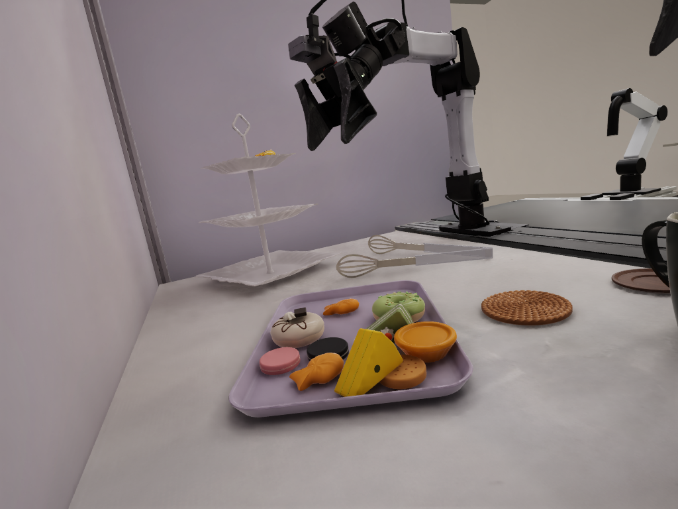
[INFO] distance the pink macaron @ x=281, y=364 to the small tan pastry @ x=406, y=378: 0.14m.
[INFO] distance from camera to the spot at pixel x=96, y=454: 0.31m.
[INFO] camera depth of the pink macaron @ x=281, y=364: 0.38m.
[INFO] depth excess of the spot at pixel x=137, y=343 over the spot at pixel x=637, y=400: 0.27m.
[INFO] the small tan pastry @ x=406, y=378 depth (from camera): 0.32m.
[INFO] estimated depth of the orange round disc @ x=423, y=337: 0.37m.
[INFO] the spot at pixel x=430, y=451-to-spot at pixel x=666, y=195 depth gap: 0.91m.
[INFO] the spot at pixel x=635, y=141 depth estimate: 1.17m.
